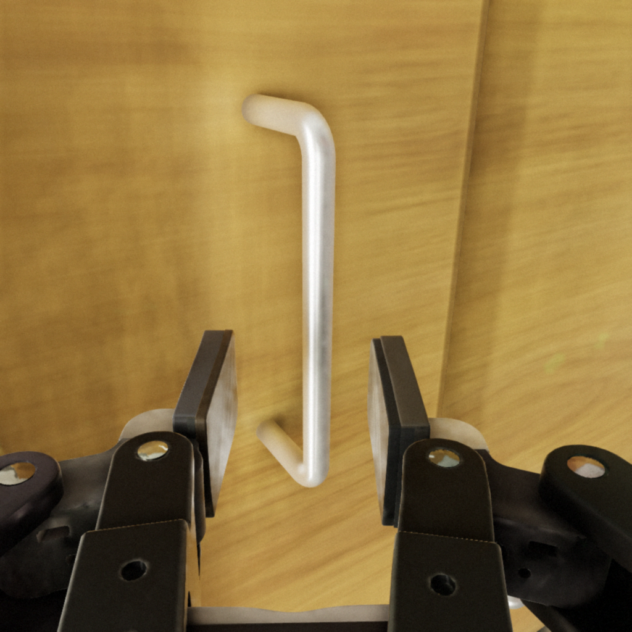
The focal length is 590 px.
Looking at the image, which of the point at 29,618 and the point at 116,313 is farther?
the point at 116,313

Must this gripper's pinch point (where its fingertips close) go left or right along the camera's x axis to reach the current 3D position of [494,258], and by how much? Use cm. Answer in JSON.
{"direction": "right", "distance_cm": 7.4}

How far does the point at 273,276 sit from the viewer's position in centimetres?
17.2

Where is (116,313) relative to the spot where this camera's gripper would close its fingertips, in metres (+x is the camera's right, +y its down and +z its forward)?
(-0.047, -0.012, 0.014)

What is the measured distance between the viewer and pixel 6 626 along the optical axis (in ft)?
0.282

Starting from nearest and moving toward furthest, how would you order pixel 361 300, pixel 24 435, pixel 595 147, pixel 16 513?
pixel 16 513 < pixel 24 435 < pixel 361 300 < pixel 595 147

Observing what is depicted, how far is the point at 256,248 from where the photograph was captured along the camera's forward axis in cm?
16.6

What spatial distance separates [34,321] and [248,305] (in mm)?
56

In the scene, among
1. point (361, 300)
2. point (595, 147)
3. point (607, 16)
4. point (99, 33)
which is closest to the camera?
point (99, 33)

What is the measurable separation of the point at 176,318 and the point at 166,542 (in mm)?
98

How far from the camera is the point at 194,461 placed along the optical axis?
9.4cm

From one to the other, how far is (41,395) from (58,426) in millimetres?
10

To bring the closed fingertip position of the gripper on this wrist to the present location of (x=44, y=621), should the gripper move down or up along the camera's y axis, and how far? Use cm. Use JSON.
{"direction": "down", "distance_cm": 3.3}

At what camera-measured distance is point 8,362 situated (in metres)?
0.140

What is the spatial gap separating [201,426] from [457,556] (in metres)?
0.049

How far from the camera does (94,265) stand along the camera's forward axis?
14.3 cm

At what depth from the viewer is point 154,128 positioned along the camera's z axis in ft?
0.456

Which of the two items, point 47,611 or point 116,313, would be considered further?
point 116,313

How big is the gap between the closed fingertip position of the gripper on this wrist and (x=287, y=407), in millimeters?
61

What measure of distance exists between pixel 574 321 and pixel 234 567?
193mm

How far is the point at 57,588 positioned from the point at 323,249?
0.272 ft

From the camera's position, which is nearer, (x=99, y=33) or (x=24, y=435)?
(x=99, y=33)

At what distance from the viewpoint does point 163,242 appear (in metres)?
0.150

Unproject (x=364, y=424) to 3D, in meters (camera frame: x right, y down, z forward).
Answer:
(0.018, 0.040, 0.218)

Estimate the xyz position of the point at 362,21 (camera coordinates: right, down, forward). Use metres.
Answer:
(0.012, -0.078, 0.158)

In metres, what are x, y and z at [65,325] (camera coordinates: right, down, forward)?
(-0.061, 0.002, 0.145)

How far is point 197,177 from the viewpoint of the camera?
0.149 meters
